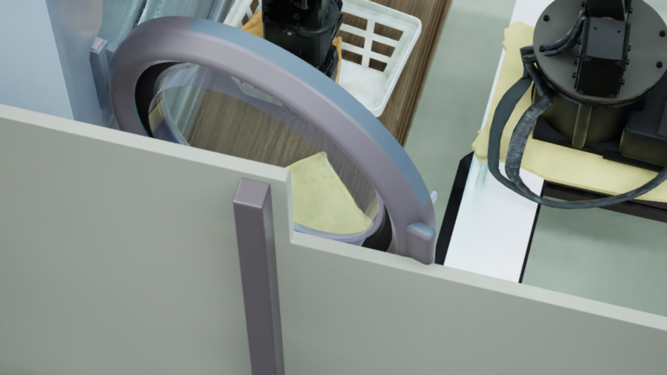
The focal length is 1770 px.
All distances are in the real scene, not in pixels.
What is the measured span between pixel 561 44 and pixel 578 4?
0.047 metres

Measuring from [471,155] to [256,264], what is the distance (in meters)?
0.246

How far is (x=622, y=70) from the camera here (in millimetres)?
1215

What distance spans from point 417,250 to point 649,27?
0.273m

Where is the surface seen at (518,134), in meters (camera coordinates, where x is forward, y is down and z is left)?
(1.278, -0.038, -0.134)

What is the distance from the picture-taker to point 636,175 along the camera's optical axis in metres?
1.305

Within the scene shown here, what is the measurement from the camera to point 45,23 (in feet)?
3.572

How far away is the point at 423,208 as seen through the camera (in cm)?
111.9

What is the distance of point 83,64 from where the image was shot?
1.165 metres

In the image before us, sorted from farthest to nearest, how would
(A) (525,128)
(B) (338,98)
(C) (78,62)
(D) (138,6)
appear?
(D) (138,6)
(A) (525,128)
(C) (78,62)
(B) (338,98)

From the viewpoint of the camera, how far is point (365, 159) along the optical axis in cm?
108.3

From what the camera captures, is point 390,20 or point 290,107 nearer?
point 290,107

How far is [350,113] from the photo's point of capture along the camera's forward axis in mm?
1074

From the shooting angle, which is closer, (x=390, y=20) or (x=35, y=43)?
(x=35, y=43)

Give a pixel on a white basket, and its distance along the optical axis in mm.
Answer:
(372, 87), 1461 mm

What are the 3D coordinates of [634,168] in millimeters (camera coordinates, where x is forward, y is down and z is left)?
(1308, -14, -223)

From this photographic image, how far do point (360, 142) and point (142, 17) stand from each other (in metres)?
0.372

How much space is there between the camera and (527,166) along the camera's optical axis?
1310mm
